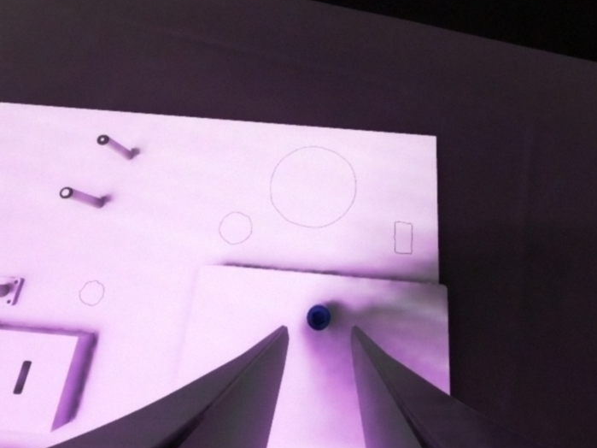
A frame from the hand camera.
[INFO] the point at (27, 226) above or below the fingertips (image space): Above.
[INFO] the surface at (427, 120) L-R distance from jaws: Right by 8.6 centimeters.
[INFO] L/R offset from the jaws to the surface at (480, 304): Right by 10.8 centimeters.
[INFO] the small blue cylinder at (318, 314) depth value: 10.9 centimeters.
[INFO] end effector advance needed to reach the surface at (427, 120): 13.2 centimeters.
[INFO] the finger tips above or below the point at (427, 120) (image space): Below.
